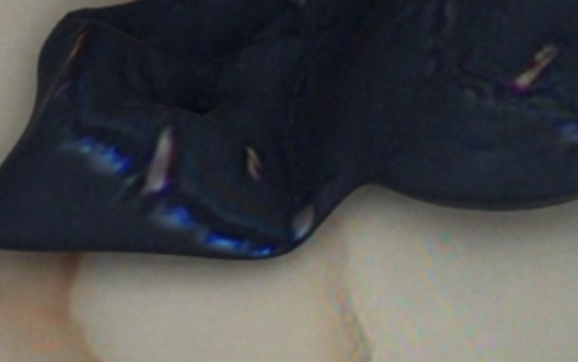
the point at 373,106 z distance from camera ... 77 cm
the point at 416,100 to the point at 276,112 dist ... 4 cm
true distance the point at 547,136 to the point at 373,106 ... 5 cm
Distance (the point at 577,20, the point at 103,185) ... 12 cm
